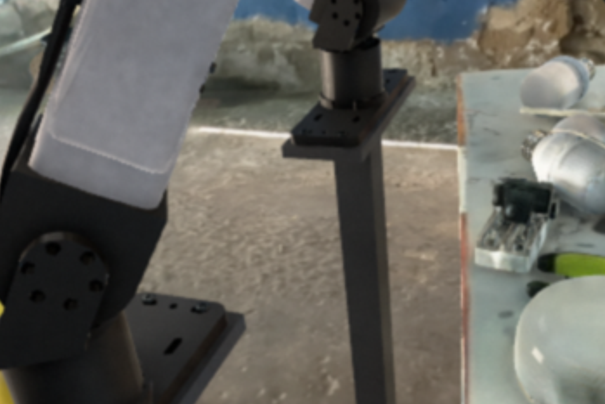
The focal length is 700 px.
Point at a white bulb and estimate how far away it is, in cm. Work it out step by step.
Pixel: (555, 84)
Opposite edges: (522, 80), (589, 83)
Apparent size = √((589 - 522)² + (83 - 80)²) = 67 px
True size ≈ 6.3 cm
Distance = focal length · true size / apparent size = 700 · 6.3 / 67 = 65.8 cm
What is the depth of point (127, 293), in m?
0.297
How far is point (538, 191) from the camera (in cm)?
46.6
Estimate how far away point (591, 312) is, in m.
0.342
